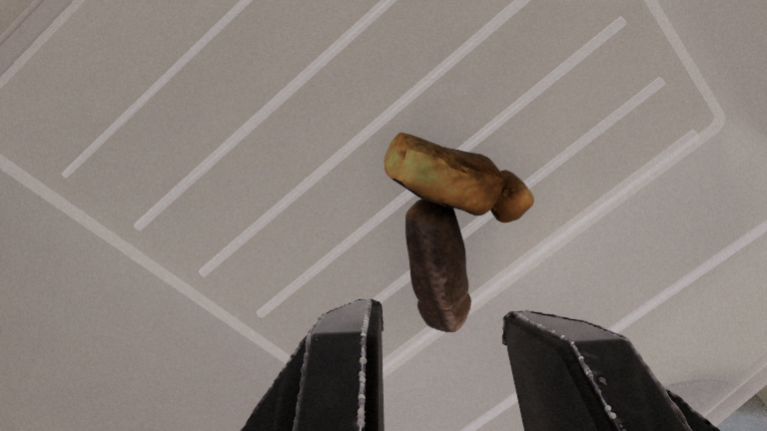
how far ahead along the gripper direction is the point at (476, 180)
Roughly 10 millimetres.

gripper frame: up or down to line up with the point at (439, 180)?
Up.

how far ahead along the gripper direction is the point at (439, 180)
Roughly 8 millimetres.

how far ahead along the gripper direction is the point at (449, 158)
Roughly 10 millimetres.

